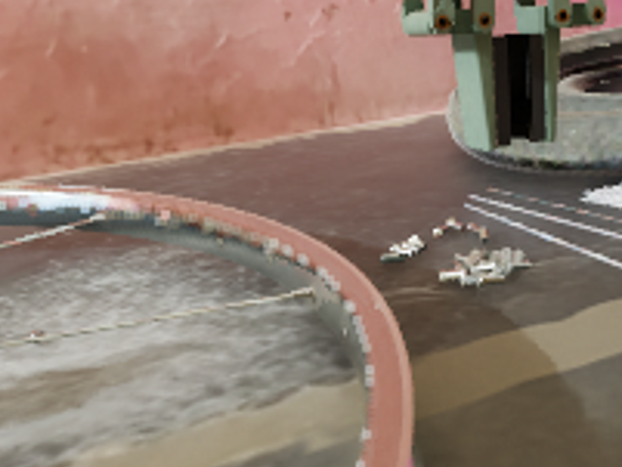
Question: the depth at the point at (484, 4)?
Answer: 0.292 m

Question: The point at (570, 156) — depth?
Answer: 0.515 m

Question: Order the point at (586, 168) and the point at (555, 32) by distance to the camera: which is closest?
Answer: the point at (555, 32)

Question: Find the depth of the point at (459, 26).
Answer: 0.296 m

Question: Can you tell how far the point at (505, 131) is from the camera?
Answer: 0.315 m

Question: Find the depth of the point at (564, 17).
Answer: 0.305 m

